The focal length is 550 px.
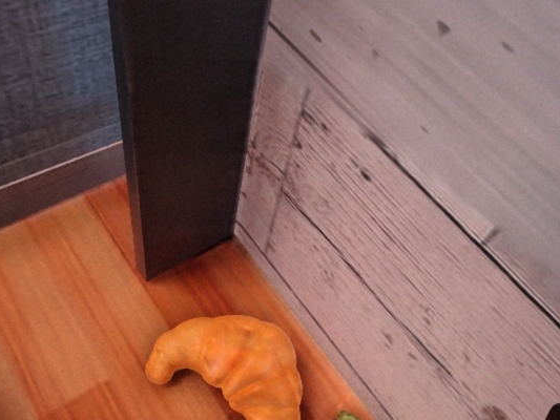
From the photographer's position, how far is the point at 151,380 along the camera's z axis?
0.212 m

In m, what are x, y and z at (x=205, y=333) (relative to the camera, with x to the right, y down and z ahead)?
(-0.029, 0.049, 0.213)

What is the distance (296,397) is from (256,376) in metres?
0.018

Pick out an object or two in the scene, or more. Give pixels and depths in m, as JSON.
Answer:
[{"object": "orange croissant", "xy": [270, 393], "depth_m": 0.201}]

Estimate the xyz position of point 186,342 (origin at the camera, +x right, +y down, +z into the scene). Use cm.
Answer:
(-3.6, 5.2, 21.2)

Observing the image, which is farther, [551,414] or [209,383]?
[209,383]

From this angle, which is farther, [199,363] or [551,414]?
[199,363]

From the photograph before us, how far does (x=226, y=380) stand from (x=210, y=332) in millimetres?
19

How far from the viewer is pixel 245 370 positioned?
0.665 feet

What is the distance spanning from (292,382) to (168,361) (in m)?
0.049

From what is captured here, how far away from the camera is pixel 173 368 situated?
8.46 inches

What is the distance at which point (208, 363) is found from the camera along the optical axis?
0.208 meters

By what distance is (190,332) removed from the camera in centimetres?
21.3

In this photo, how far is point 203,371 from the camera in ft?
0.694

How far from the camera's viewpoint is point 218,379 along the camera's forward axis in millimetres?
207

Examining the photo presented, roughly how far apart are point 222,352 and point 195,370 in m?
0.018

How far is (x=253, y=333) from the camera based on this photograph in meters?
0.211
